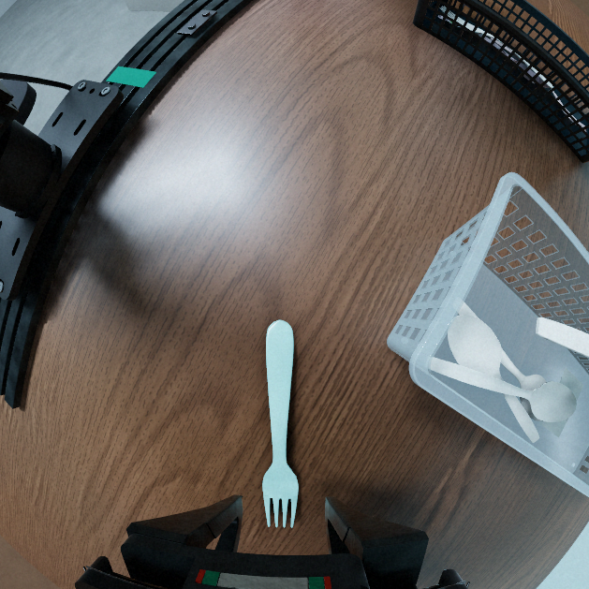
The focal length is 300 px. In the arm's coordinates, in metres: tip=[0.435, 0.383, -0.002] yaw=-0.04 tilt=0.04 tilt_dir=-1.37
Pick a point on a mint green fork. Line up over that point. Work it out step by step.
Mint green fork: pixel (278, 391)
Where the gripper would land: (285, 458)
Gap right in the image ≈ -0.005 m
Gap up in the image ≈ 0.051 m
Image right, in the arm's axes = (cos(yaw), sin(yaw)) = (cos(-0.04), sin(-0.04)) = (0.999, -0.040)
Image up, in the arm's axes = (-sin(yaw), cos(yaw)) = (0.040, 0.999)
Move = gap right × image right + gap up × image up = -0.005 × (0.999, -0.040) + 0.051 × (0.040, 0.999) = (-0.003, 0.051) m
New position = tip + move = (0.435, 0.383) + (-0.003, 0.051) = (0.432, 0.434) m
Distance to move = √((-0.003)² + 0.051²) = 0.051 m
Lined up before moving (within 0.02 m)? 0.051 ≥ 0.02, so no
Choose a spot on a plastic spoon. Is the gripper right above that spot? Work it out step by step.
Plastic spoon: pixel (552, 398)
Where the gripper would land: (285, 458)
Gap right in the image ≈ 0.231 m
Gap up in the image ≈ 0.025 m
Image right, in the arm's axes = (cos(yaw), sin(yaw)) = (cos(-0.04), sin(-0.04)) = (0.999, -0.040)
Image up, in the arm's axes = (-sin(yaw), cos(yaw)) = (0.040, 0.999)
Move = gap right × image right + gap up × image up = 0.231 × (0.999, -0.040) + 0.025 × (0.040, 0.999) = (0.232, 0.016) m
New position = tip + move = (0.435, 0.383) + (0.232, 0.016) = (0.667, 0.399) m
Distance to move = √(0.232² + 0.016²) = 0.233 m
Lined up (within 0.02 m)? 0.233 ≥ 0.02, so no
